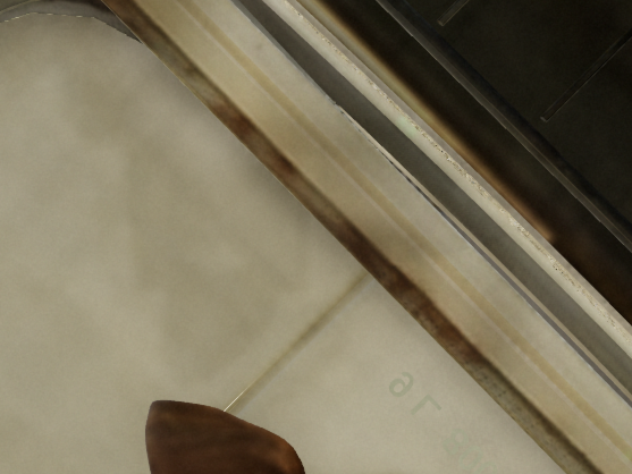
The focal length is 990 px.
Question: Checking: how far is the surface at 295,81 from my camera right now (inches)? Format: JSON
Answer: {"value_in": 7.3}

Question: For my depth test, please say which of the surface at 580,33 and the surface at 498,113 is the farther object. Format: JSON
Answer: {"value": "surface at 580,33"}

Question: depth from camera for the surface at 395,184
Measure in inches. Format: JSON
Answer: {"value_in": 7.3}

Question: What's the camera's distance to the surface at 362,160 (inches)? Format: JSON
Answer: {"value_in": 7.3}

